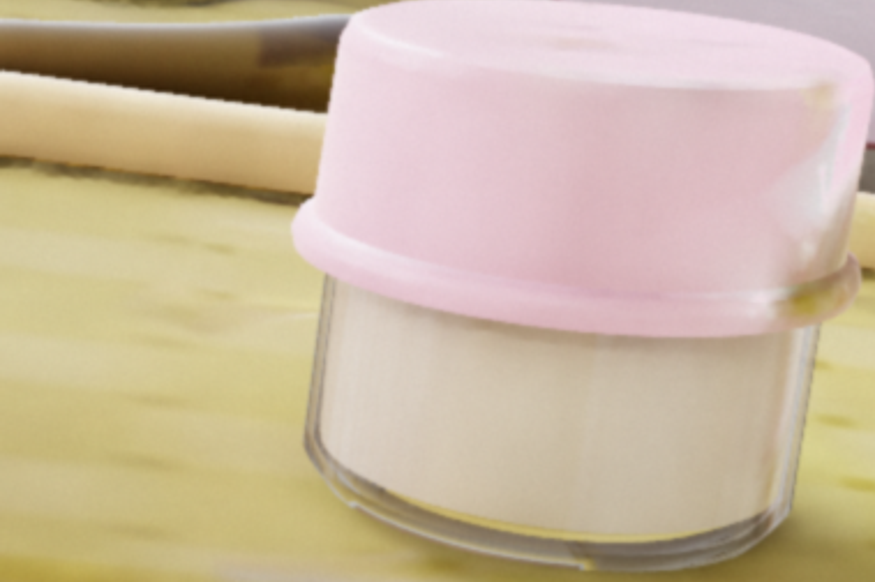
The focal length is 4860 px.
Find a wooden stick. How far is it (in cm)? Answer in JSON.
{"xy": [208, 144], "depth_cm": 60.3}
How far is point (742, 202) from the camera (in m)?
0.47
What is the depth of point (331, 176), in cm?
47.9
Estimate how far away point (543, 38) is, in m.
0.48
